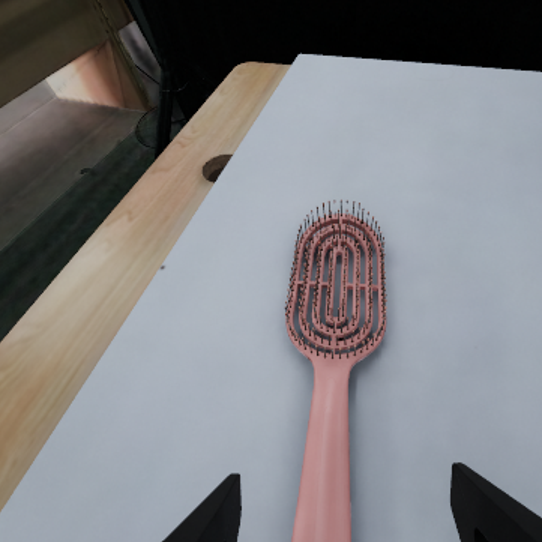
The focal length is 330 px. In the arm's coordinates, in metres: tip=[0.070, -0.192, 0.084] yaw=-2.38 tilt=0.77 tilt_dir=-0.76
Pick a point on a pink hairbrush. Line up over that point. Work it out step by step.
Pink hairbrush: at (325, 454)
Where the gripper would land: (343, 488)
Offset right in the picture ≈ -0.010 m
Offset up in the picture ≈ 0.015 m
Picture right, in the arm's axes = (cos(yaw), sin(yaw)) = (cos(-2.38), sin(-2.38)) = (-0.724, -0.690)
Picture up, in the arm's axes = (-sin(yaw), cos(yaw)) = (0.690, -0.724)
Move = offset right × picture right + offset up × picture up = -0.010 × (-0.724, -0.690) + 0.015 × (0.690, -0.724) = (0.018, -0.004) m
Target = tip + move = (0.070, -0.192) + (0.018, -0.004) = (0.088, -0.196) m
Length of the move = √(0.018² + (-0.004)²) = 0.018 m
Lined up before moving (within 0.02 m)? 0.018 < 0.02, so yes
